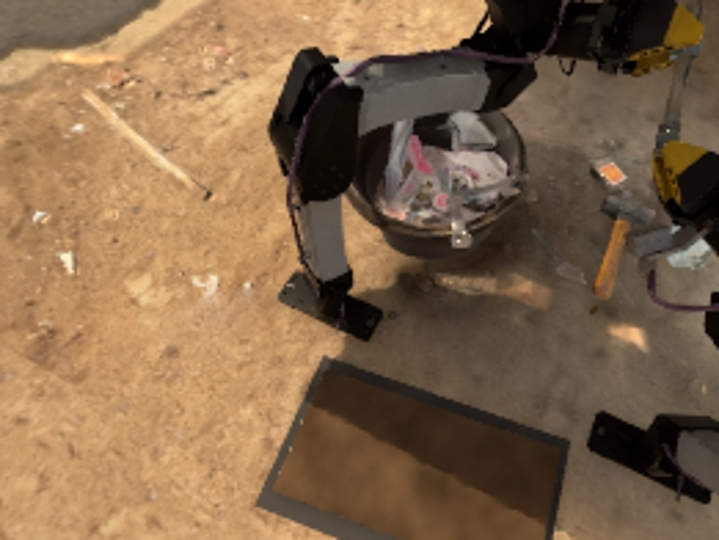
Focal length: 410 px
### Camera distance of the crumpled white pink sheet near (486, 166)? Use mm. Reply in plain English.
837 millimeters, roughly.

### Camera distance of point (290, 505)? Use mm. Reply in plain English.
I'd estimate 660 millimeters.

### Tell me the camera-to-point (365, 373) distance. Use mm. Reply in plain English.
I'd say 742 millimeters.

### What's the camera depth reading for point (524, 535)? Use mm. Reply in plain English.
565 millimeters, roughly.

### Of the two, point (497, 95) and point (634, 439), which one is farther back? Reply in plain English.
My answer is point (634, 439).

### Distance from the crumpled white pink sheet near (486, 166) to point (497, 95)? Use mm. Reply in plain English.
I get 350 millimeters.

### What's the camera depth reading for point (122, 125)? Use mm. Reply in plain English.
Around 1116 millimeters.

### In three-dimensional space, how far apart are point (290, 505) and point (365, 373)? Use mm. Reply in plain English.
Close to 237 millimeters.

